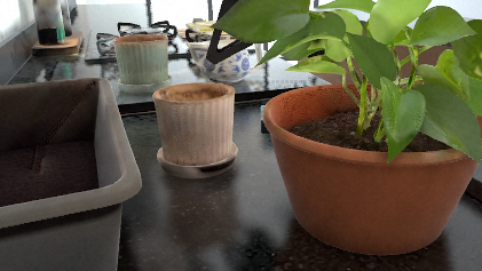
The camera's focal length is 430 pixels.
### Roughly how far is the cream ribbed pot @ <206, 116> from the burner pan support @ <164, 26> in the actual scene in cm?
95.1 cm

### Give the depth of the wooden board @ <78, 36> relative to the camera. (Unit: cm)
135.1 cm

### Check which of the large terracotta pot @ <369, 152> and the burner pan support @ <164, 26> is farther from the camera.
the burner pan support

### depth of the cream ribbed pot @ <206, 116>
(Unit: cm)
49.3 cm

